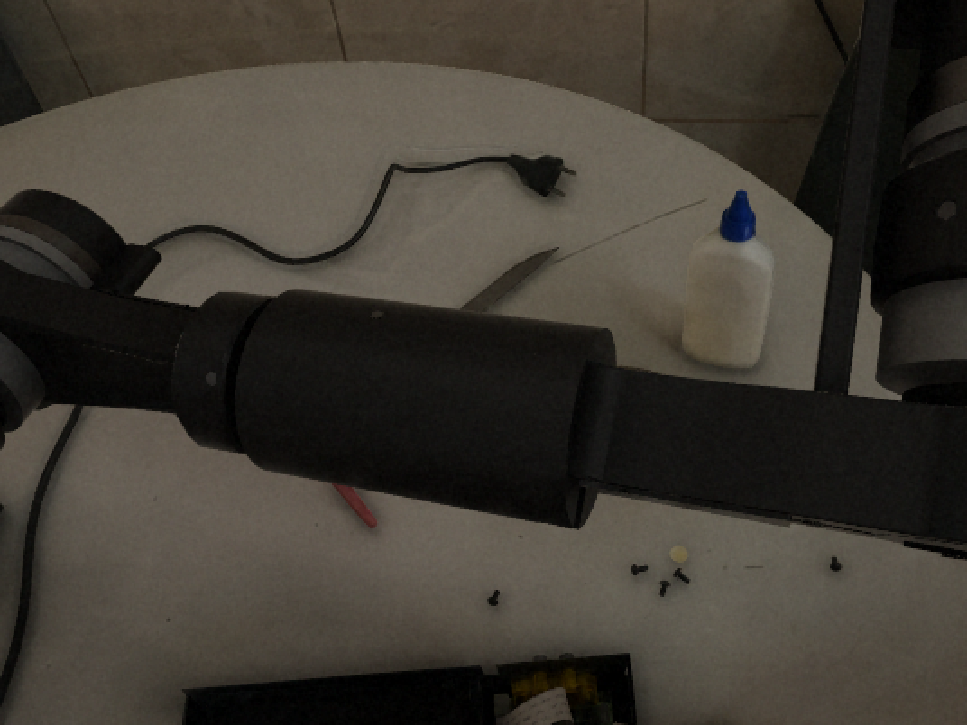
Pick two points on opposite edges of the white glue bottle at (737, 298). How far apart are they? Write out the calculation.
Actual span ≈ 5.3 cm
Edge pixels: (685, 291), (770, 303)
Apparent span = √((770 - 685)² + (303 - 291)²) = 86 px
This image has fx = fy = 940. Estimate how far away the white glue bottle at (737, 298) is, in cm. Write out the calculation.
Depth = focal length · actual span / apparent span = 940 · 5.3 / 86 = 57.9 cm
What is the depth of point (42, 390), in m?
0.33
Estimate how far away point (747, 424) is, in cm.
24.6
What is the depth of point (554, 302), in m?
0.69
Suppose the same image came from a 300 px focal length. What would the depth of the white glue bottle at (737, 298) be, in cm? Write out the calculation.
Depth = focal length · actual span / apparent span = 300 · 5.3 / 86 = 18.5 cm
